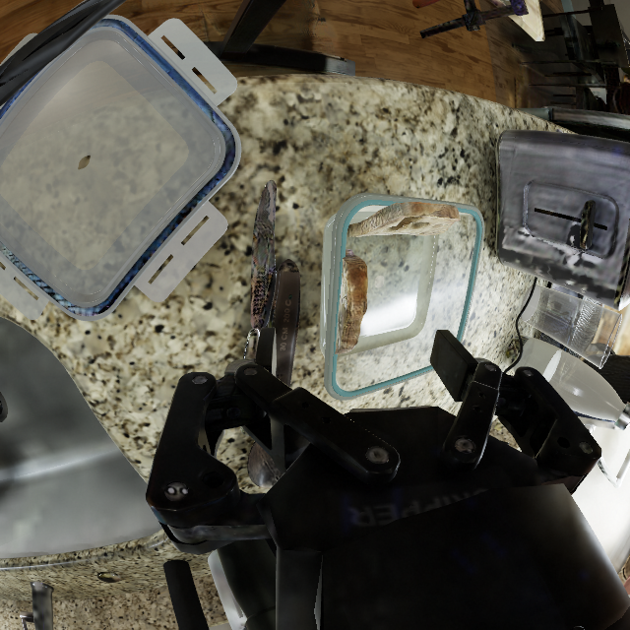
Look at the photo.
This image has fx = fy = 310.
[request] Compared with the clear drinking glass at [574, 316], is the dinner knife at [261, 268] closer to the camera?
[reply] yes
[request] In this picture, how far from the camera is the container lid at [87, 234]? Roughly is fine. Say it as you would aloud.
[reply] seventeen centimetres
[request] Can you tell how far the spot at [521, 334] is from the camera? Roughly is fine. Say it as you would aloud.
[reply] fifty centimetres
